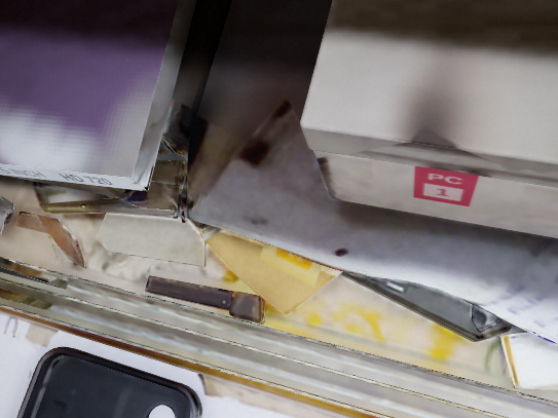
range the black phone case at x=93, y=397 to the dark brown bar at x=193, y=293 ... 7 centimeters
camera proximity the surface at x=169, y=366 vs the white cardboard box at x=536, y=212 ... the white cardboard box at x=536, y=212
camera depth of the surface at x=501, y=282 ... 20 centimeters
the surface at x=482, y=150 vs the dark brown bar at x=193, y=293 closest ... the surface at x=482, y=150
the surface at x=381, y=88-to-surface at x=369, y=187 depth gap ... 3 centimeters
